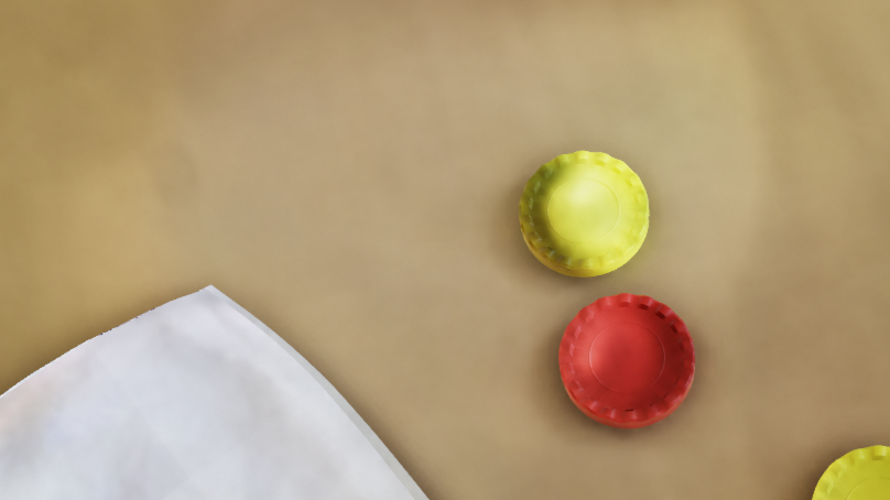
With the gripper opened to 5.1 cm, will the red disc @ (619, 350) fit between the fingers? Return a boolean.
true
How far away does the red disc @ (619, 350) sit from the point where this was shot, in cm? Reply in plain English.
The camera is 38.3 cm from the red disc @ (619, 350).
